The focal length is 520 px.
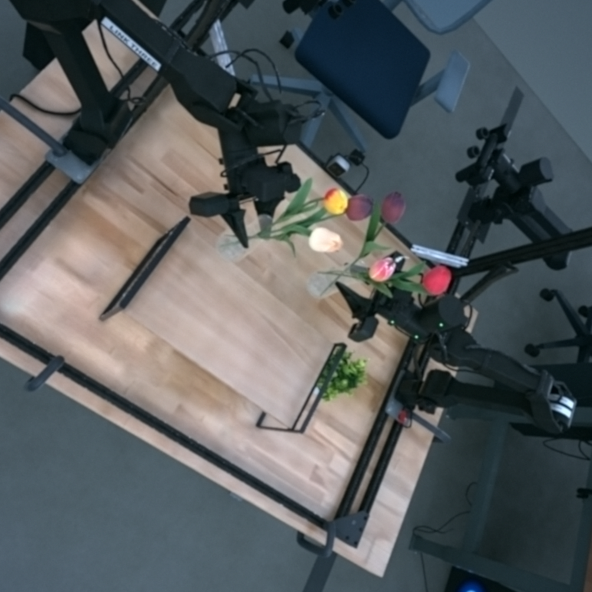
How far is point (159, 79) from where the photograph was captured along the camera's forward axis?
40.13 inches

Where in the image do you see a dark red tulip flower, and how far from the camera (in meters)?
(394, 212), 0.788 meters

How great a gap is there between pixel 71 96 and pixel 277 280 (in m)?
0.559

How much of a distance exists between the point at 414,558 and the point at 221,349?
1.807 metres

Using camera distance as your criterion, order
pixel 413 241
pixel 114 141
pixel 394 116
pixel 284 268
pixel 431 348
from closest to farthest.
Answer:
pixel 114 141, pixel 431 348, pixel 284 268, pixel 394 116, pixel 413 241

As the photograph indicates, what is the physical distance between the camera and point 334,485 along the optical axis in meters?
1.188

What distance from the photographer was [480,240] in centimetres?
154.3

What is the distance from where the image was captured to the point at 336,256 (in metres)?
1.292

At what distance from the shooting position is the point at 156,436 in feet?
3.291

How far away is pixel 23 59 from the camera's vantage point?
69.31 inches

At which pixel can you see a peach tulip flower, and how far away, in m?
(322, 238), 0.686 m

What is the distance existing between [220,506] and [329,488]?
83.3 centimetres

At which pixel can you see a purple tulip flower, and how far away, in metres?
[361, 203], 0.730 metres

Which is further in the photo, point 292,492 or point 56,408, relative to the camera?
point 56,408

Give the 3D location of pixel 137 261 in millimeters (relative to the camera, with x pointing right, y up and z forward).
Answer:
(-313, 68, 1036)

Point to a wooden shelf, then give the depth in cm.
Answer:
[238, 308], 97.2 cm

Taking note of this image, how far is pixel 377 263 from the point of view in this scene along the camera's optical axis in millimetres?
837

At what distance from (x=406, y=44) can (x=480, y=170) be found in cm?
97.3

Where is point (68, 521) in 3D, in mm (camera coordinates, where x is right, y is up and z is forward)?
(-702, -694, 1618)

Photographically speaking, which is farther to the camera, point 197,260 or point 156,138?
point 156,138

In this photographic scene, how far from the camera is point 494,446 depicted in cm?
219.6

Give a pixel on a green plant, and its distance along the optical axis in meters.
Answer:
(335, 386), 1.093 meters
